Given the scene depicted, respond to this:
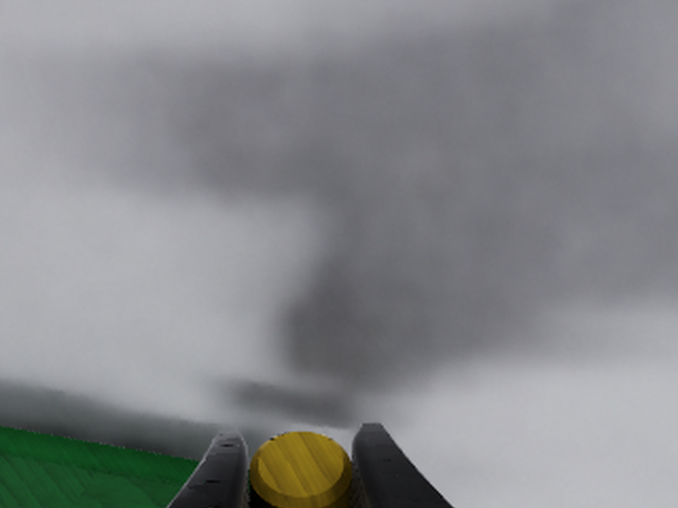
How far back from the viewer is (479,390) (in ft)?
0.455

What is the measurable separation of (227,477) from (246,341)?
0.051 metres

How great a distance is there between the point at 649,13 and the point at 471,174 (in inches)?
1.42

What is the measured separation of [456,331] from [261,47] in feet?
0.218

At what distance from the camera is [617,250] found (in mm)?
117

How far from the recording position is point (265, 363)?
0.146 m

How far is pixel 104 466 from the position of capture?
0.529 ft

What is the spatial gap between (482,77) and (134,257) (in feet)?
0.260

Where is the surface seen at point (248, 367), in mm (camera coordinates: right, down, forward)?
(-20, 26, 147)

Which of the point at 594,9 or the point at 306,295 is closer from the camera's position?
the point at 594,9

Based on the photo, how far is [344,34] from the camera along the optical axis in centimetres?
10.8

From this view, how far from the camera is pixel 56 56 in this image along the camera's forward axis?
11.9 cm

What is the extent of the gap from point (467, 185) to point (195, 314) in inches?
2.59

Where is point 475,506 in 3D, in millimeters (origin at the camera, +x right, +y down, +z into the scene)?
(34, 63, 156)

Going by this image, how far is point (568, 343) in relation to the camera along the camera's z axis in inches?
5.07

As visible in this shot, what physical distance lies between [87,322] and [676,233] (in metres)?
0.125

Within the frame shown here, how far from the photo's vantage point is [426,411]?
14.4cm

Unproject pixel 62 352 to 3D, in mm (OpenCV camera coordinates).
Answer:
(-67, 24, 156)

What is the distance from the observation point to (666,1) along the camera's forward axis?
97 millimetres

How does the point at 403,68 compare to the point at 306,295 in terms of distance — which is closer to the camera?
the point at 403,68
